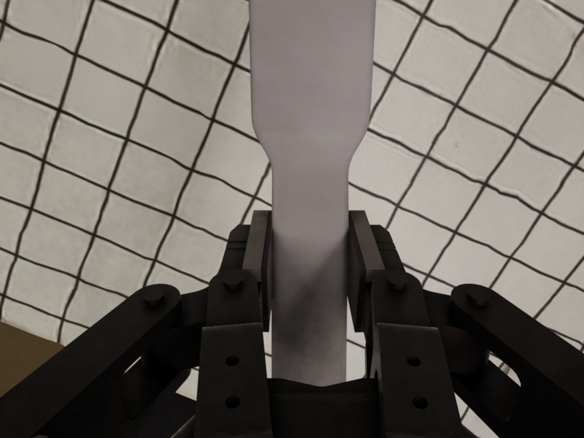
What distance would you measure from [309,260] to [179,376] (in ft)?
0.165

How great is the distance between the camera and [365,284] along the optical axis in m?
0.117

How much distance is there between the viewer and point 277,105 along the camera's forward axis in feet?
0.431

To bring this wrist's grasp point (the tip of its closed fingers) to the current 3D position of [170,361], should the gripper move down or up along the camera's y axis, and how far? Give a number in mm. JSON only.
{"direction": "down", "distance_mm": 26}

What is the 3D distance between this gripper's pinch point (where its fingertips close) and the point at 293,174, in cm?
2.6

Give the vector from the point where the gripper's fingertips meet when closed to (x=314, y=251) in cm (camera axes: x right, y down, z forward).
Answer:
(0.1, 0.2, -1.2)

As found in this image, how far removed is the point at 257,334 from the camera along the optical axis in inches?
3.40

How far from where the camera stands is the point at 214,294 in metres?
0.105

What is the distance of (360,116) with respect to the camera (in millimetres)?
133

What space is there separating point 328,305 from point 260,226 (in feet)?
0.109

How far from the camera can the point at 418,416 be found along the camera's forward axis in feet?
0.230

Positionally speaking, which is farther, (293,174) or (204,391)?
(293,174)

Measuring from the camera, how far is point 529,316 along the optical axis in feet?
0.322

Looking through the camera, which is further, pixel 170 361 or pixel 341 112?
pixel 341 112

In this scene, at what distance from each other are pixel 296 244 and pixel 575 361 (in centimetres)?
7.6

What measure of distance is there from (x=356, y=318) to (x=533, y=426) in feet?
0.159

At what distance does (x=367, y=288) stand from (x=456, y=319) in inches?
0.91

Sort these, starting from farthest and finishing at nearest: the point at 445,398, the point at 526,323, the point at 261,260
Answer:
the point at 261,260, the point at 526,323, the point at 445,398

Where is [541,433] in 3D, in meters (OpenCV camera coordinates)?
(0.050, 0.043, 0.087)

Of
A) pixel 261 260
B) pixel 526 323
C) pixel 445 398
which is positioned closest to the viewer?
pixel 445 398

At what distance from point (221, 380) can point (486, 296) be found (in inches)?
2.51

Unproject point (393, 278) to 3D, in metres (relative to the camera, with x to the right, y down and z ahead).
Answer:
(0.025, 0.015, 0.108)

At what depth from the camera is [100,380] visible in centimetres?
8.4

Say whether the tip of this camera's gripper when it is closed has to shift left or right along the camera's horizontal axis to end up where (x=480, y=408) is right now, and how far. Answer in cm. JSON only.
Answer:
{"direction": "right", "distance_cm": 3.8}

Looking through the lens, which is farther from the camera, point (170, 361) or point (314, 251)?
point (314, 251)

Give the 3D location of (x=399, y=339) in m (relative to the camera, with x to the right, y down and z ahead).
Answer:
(0.021, 0.023, 0.085)

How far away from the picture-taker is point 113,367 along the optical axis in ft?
0.285
